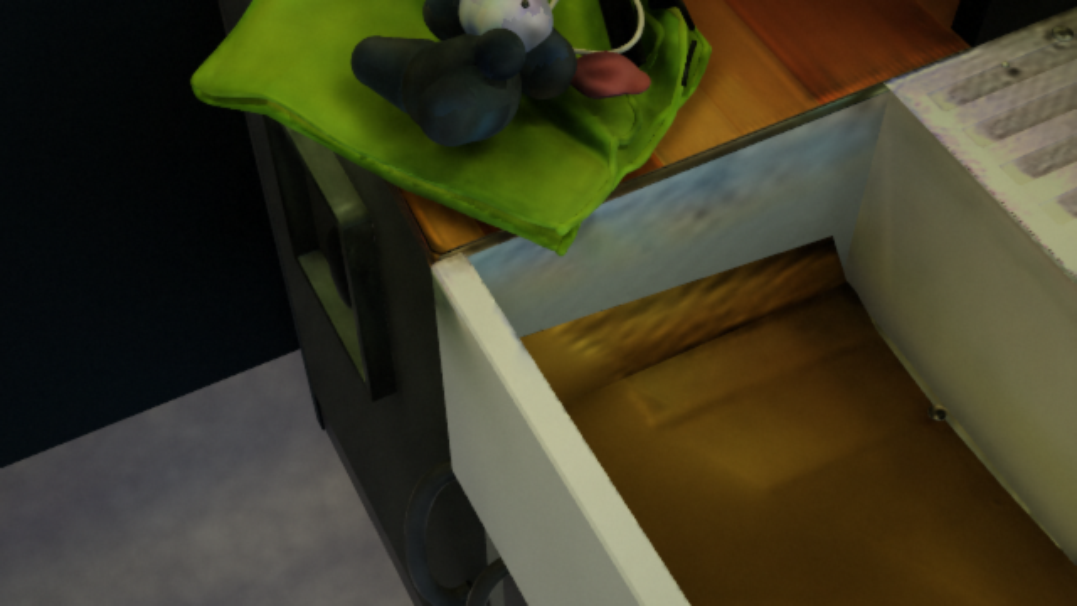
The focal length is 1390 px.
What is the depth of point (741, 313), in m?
0.506
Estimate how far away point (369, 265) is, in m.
0.582
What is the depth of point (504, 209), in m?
0.405
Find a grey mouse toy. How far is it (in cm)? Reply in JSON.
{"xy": [461, 91], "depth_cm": 37.9}
